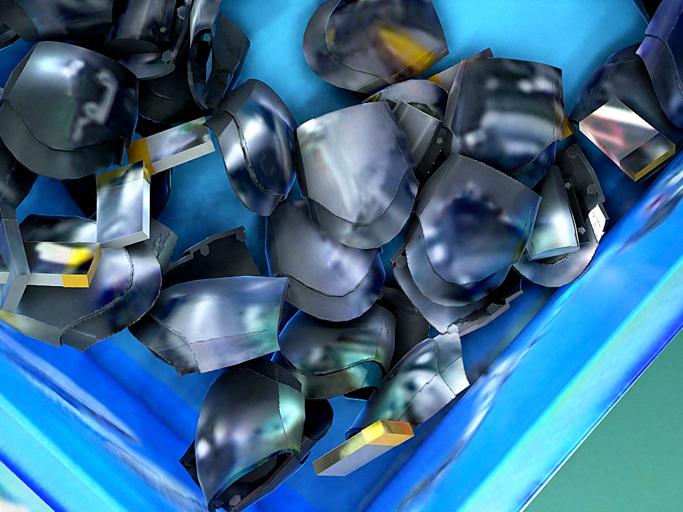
camera-to-glossy curved casing at (242,437) distance:
13 inches.
d(pixel (97,321), the glossy curved casing at (242,437)):
3 inches.
lens-to-pixel (392,166) distance:
15 inches.
pixel (97,321) z-depth:
13 inches.
